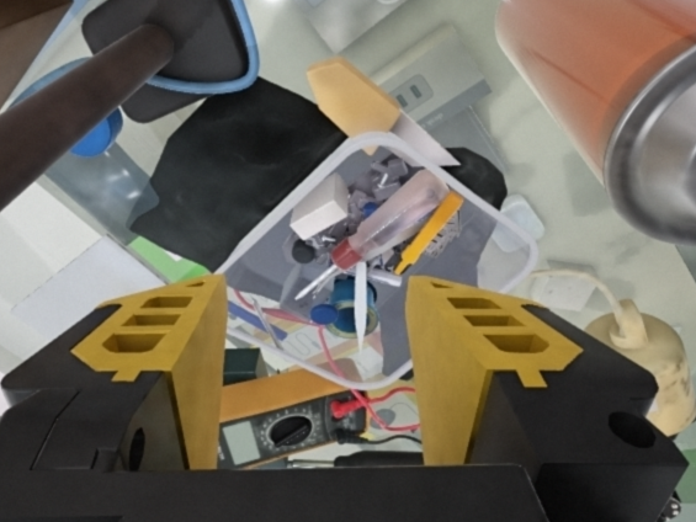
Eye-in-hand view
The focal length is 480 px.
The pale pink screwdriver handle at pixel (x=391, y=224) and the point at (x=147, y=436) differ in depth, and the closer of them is the point at (x=147, y=436).
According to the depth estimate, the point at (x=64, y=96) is 0.159 m from the camera.
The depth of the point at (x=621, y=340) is 0.358 m.
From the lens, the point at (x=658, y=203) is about 0.140 m away.
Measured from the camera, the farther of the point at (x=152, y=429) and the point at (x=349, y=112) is the point at (x=349, y=112).
